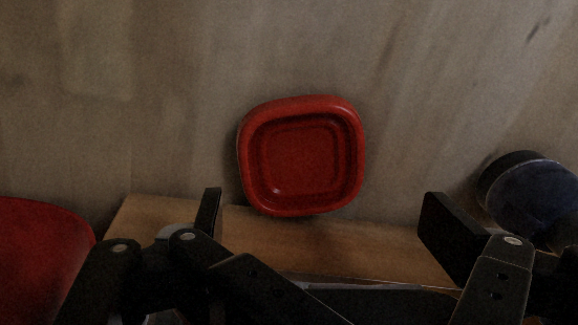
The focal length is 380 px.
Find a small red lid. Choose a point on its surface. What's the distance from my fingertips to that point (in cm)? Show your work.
Where the fingertips would meet: at (316, 199), depth ~ 17.2 cm
Small red lid: at (320, 165), depth ~ 20.6 cm
Forward = object depth - fingertip depth = 20.6 - 17.2 = 3.4 cm
Right of the fingertips ~ 0.8 cm
Down from the fingertips ~ -1.7 cm
Distance = sqrt(forward**2 + right**2 + down**2) = sqrt(3.4**2 + 0.8**2 + (-1.7)**2) = 3.9 cm
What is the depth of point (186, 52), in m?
0.181
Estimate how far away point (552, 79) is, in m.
0.190
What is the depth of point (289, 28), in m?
0.177
